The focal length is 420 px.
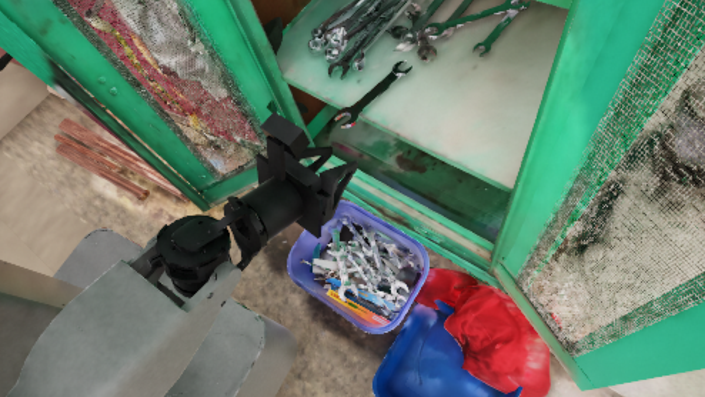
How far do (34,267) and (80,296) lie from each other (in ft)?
3.614

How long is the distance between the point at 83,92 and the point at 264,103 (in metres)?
0.304

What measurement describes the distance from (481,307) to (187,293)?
0.586 m

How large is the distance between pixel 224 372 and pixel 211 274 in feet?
1.382

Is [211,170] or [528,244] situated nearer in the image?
[528,244]

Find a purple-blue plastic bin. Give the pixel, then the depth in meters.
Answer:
(306, 280), 0.998 meters

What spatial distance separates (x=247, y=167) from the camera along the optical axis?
943 mm

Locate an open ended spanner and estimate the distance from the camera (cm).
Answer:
(420,26), 76.3 cm

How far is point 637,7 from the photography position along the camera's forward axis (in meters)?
0.264

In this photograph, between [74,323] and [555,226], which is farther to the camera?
[555,226]

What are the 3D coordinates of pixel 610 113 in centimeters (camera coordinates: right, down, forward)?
(20.4, -6.7, 33.0)

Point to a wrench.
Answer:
(341, 13)

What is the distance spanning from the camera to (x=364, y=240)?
3.393ft

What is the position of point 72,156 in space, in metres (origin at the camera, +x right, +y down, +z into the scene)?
(-0.899, -0.135, 1.357)

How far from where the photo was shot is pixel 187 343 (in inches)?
15.40

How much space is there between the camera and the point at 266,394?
0.833 m

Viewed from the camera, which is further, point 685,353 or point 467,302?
point 467,302

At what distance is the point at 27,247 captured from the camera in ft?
4.147

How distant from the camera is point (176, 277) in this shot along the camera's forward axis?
389 mm

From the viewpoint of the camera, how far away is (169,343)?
366mm
